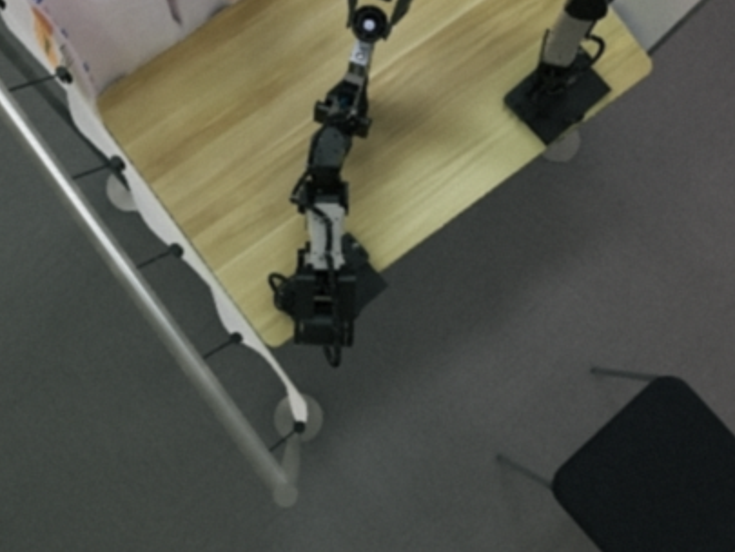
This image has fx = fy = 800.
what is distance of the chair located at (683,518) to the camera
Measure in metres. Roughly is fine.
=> 1.9
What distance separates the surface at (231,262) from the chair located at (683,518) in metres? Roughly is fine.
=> 1.2
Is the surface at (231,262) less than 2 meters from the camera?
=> yes
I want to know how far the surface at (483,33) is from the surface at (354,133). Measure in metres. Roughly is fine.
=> 0.4
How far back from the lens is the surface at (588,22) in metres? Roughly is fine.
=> 1.4
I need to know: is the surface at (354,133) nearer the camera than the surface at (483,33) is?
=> yes
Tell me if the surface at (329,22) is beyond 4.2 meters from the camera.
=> no
